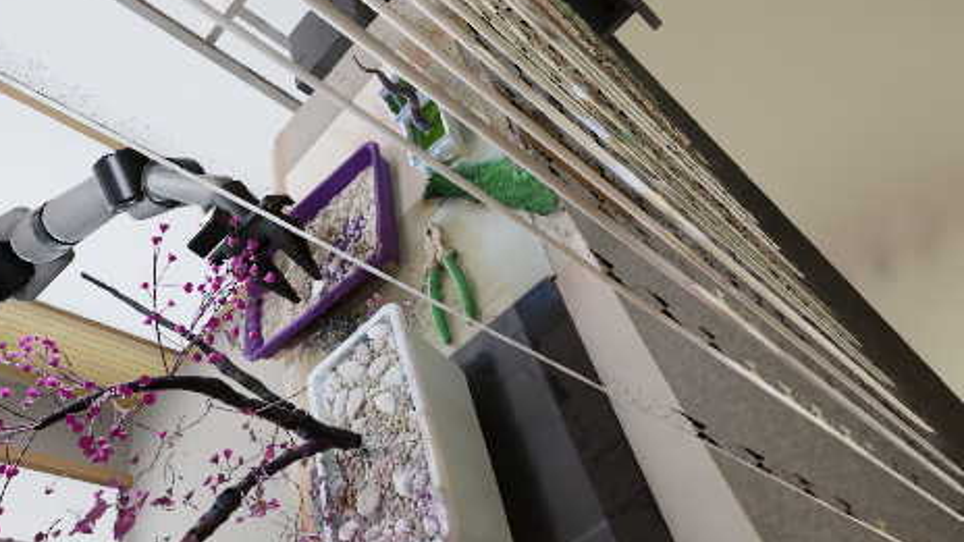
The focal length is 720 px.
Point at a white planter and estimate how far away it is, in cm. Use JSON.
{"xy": [433, 451], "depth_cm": 59.5}
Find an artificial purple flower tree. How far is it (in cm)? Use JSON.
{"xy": [318, 443], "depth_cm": 63.7}
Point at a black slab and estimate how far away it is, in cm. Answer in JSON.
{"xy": [580, 480], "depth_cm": 62.6}
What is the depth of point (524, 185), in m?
0.845
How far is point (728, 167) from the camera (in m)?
1.663
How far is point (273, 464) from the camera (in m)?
0.613
